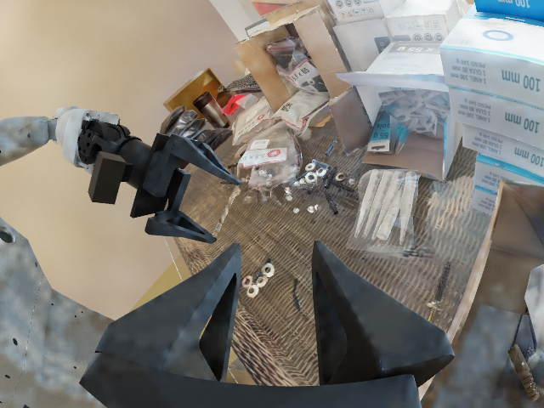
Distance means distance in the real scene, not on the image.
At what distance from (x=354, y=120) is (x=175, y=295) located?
1.470ft

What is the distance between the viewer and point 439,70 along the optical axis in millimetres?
287

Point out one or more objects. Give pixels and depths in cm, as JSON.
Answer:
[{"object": "white carton", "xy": [388, 72], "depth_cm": 27.1}]

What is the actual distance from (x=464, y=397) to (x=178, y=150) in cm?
35.0

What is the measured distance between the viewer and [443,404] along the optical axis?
0.11 meters

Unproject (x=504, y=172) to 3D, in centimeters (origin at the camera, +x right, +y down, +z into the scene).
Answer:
(27.6, -3.8, 19.5)

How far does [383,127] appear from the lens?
0.43 m

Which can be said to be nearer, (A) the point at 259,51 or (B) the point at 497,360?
(B) the point at 497,360

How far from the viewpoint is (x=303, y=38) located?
0.46 m

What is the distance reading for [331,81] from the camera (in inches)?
20.81

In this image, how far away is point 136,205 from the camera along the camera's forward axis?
0.820 ft

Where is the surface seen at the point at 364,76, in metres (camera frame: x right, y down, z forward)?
(0.135, -0.187, 0.306)

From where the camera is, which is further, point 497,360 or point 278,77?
point 278,77

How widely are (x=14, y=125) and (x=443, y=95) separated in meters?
0.89

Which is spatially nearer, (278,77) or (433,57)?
(433,57)

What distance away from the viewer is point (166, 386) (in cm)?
3.4

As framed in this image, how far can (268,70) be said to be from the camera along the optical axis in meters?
0.62

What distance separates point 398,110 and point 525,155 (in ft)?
0.88
